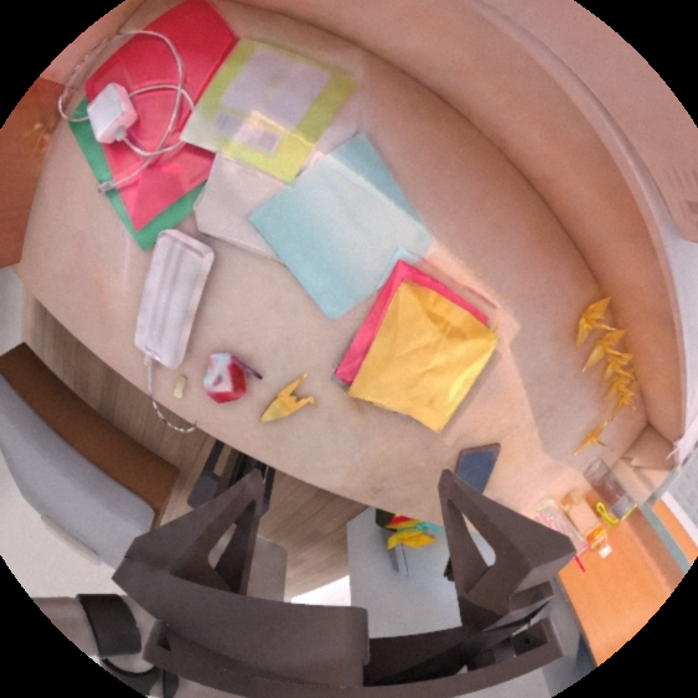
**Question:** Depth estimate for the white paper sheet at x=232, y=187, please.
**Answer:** 9.5 inches

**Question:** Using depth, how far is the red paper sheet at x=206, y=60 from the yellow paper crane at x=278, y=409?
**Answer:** 17.6 inches

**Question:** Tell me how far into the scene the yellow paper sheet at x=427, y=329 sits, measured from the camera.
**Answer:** 12.1 inches

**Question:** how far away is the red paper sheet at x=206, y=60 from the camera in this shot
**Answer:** 6.6 inches

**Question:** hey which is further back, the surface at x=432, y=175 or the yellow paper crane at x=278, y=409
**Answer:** The yellow paper crane at x=278, y=409

